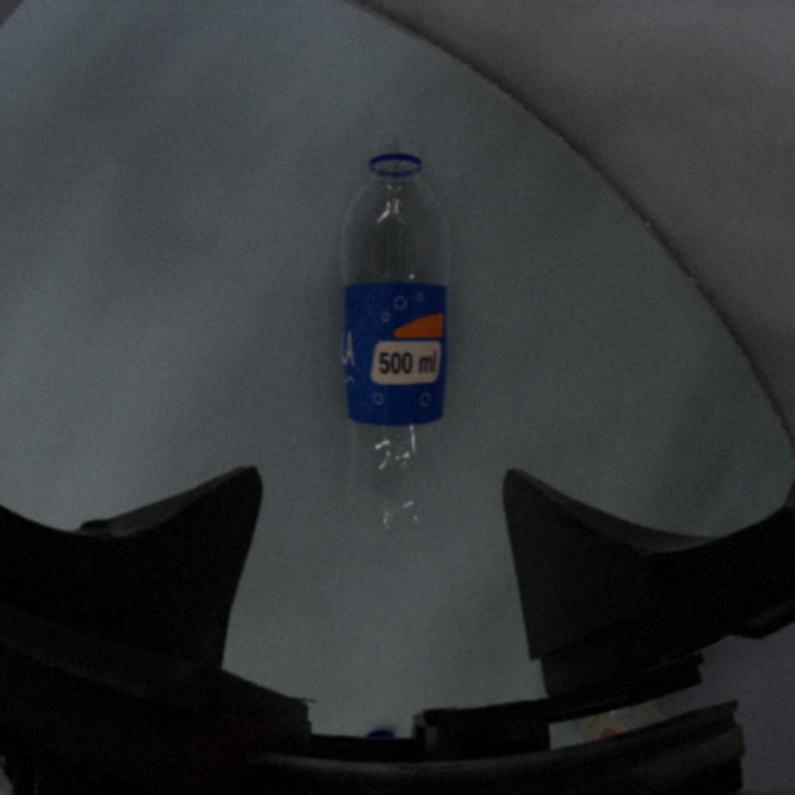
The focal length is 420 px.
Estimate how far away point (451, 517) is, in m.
0.292
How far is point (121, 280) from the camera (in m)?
0.220
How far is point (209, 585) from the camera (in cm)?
10.0
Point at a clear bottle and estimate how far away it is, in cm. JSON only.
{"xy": [416, 254], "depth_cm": 19.6}
